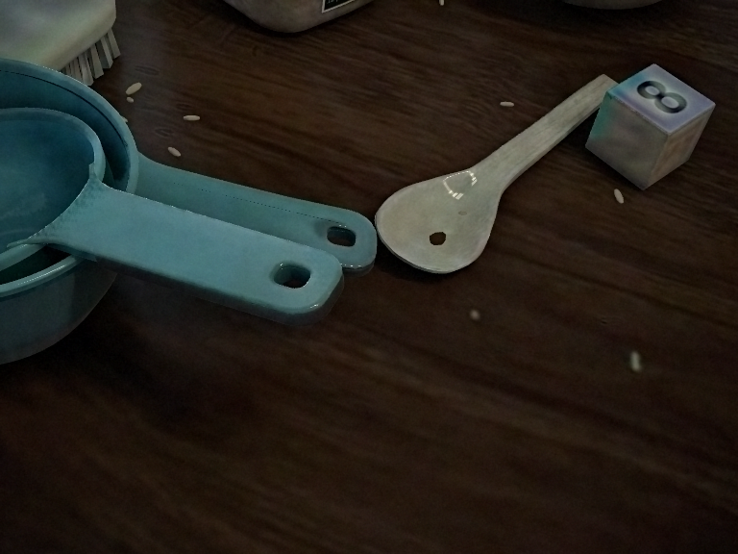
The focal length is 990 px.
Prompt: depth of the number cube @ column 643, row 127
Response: 35.6 centimetres

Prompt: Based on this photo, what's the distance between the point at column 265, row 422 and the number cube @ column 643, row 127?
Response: 17.5 centimetres

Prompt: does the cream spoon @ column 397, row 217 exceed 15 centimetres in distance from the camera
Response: yes

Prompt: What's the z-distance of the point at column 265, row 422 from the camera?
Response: 28.8 centimetres

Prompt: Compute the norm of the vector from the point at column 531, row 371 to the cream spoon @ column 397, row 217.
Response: 7.1 centimetres

